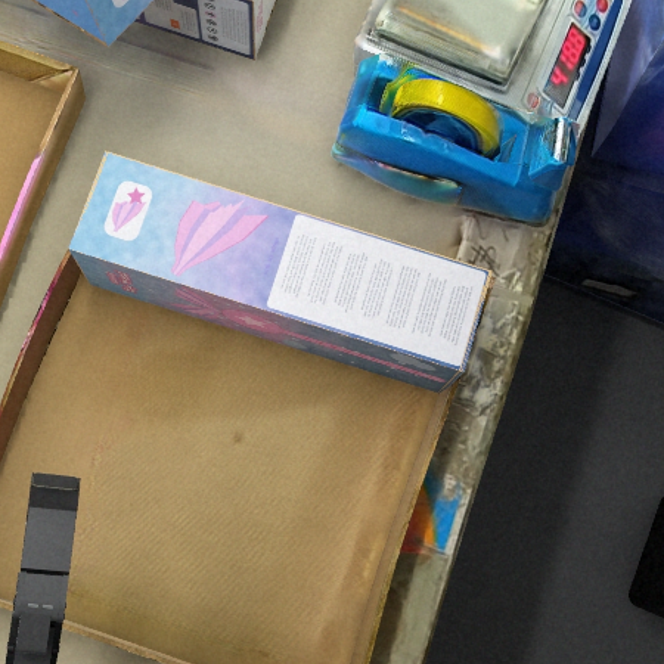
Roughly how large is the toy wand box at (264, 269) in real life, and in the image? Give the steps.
Physical span ≈ 31.8 cm
Edge pixels: (82, 213), (474, 334)
Span in the image = √((474 - 82)² + (334 - 213)²) = 410 px
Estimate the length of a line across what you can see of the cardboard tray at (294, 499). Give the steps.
Physical span ≈ 28.1 cm
Edge pixels: (138, 655), (242, 332)
Span in the image = √((242 - 138)² + (655 - 332)²) = 339 px
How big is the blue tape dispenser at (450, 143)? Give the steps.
Physical span ≈ 19.1 cm
Edge pixels: (345, 105), (561, 183)
Span in the image = √((561 - 345)² + (183 - 105)²) = 230 px
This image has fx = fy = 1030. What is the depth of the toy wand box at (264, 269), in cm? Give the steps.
Distance from the camera = focal length · physical span / span in the image = 1030 · 31.8 / 410 = 79.9 cm
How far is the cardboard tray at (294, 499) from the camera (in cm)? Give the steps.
Distance from the camera = focal length · physical span / span in the image = 1030 · 28.1 / 339 = 85.4 cm
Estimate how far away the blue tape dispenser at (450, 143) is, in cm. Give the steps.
Distance from the camera = focal length · physical span / span in the image = 1030 · 19.1 / 230 = 85.5 cm
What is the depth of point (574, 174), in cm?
116.9
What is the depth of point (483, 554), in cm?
129.0
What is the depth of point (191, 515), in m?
0.858
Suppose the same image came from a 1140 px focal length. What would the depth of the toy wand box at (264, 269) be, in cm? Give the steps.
Distance from the camera = focal length · physical span / span in the image = 1140 · 31.8 / 410 = 88.4 cm
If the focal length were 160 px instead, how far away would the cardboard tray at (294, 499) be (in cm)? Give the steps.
Distance from the camera = focal length · physical span / span in the image = 160 · 28.1 / 339 = 13.3 cm
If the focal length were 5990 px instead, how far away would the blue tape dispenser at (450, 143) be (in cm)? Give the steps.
Distance from the camera = focal length · physical span / span in the image = 5990 · 19.1 / 230 = 497.4 cm
